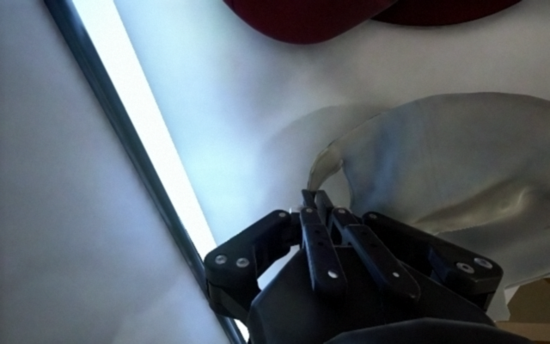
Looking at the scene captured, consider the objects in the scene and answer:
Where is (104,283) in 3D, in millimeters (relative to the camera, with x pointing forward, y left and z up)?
(147, 135, -88)

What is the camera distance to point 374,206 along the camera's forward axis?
0.421ft

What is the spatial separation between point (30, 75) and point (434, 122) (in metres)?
0.254

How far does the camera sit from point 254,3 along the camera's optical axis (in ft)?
0.406

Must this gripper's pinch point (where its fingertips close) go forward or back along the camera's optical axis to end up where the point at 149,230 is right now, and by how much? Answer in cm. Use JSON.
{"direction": "forward", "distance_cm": 2.5}

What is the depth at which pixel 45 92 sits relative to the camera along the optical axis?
0.405 feet

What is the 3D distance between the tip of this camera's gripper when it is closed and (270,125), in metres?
0.091

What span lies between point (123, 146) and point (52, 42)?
0.266ft

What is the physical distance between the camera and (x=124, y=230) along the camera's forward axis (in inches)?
6.58

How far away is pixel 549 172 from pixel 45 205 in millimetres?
293

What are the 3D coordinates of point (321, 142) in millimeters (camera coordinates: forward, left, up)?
(202, -51, 32)

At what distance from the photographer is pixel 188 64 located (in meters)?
0.181

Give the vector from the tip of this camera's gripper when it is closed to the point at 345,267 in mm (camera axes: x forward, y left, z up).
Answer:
(-89, 4, -15)

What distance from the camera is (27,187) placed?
0.364ft

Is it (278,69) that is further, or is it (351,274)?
(278,69)

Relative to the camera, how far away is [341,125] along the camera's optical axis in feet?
0.627

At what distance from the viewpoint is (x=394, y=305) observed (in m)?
0.064

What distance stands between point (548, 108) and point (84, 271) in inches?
12.33

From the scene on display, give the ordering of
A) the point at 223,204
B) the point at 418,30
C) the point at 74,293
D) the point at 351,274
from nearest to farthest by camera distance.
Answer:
the point at 351,274 → the point at 74,293 → the point at 418,30 → the point at 223,204

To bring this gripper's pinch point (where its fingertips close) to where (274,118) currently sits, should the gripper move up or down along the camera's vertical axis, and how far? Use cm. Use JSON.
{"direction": "up", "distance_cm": 8.2}

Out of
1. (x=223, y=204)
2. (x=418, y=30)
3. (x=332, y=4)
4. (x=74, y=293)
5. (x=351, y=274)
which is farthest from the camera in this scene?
(x=223, y=204)

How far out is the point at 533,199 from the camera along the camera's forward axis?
123mm

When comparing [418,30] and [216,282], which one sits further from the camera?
[418,30]

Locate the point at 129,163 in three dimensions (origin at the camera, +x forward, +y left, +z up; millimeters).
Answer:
(179, 140, 8)

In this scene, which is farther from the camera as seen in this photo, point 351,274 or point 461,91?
point 461,91

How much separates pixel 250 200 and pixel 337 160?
14.1 cm
